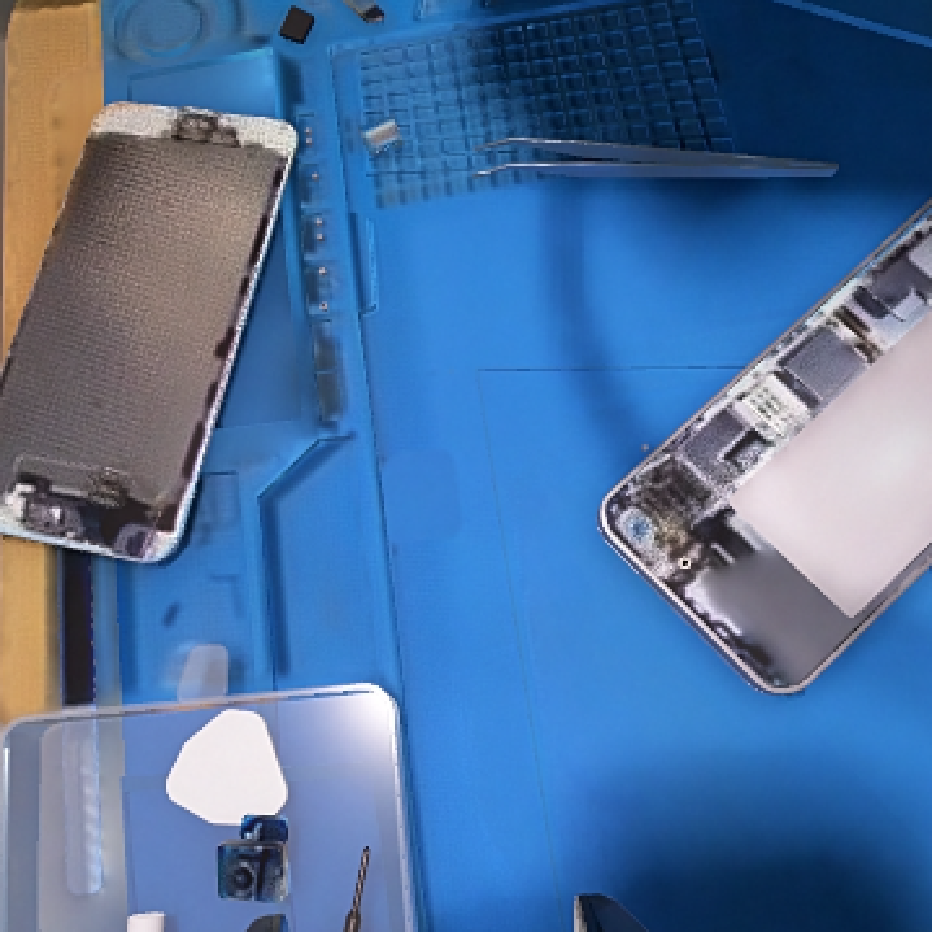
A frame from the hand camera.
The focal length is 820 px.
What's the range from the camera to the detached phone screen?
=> 26.0 cm
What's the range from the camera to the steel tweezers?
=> 25.3 cm
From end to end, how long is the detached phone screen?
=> 15.1 cm
